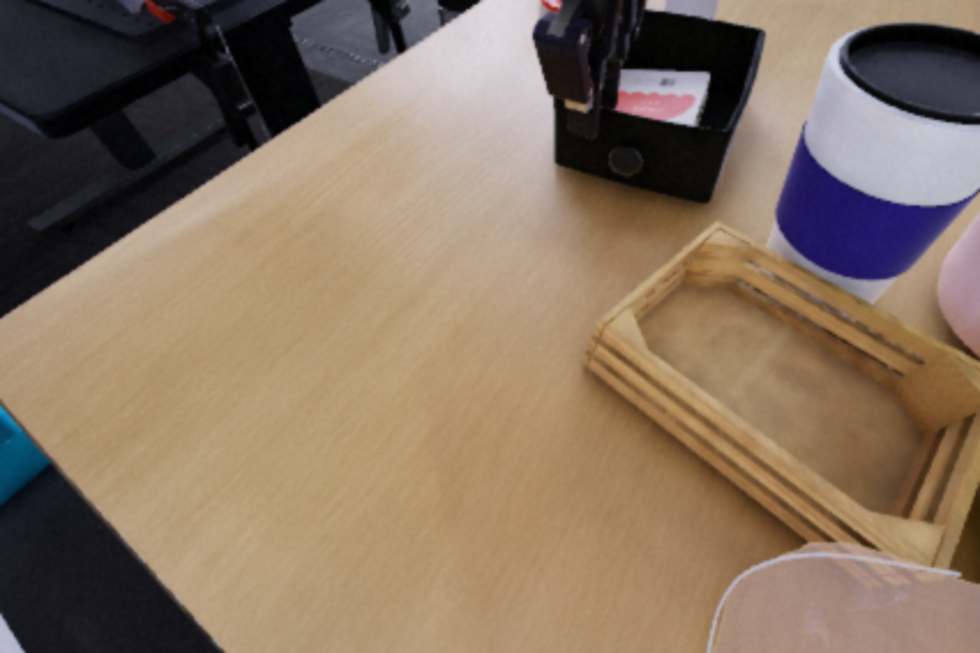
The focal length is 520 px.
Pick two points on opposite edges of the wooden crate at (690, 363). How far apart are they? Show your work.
Real span ≈ 12.1 cm
Edge pixels: (747, 493), (853, 295)
Apparent span = sqrt((853 - 747)^2 + (493 - 295)^2) = 225 px
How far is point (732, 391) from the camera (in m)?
0.301
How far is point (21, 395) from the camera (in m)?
0.323
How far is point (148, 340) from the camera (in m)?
0.346
